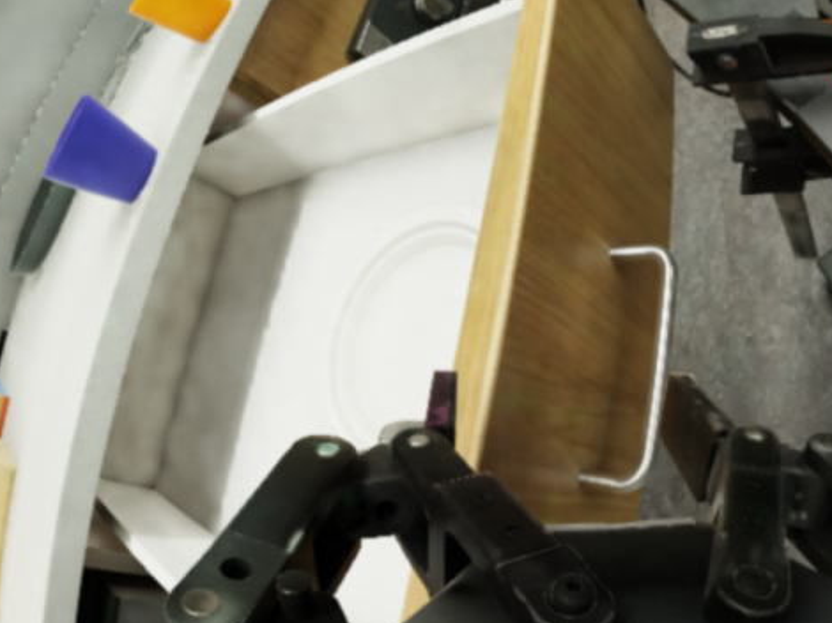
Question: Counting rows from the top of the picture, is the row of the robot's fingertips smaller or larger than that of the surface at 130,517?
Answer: smaller

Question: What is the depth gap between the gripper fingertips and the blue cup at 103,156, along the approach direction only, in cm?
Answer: around 21.8 centimetres

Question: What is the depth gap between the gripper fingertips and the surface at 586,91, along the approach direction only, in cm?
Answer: around 10.8 centimetres

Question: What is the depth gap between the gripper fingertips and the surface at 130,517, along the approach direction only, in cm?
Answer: around 18.5 centimetres

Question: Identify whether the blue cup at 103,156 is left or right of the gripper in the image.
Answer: left

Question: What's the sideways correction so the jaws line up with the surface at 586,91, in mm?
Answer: right 25 millimetres

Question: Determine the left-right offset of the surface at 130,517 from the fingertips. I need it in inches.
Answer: left 12.6 inches

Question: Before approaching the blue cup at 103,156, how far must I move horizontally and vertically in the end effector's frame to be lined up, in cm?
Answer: left 30.5 centimetres, up 6.8 centimetres

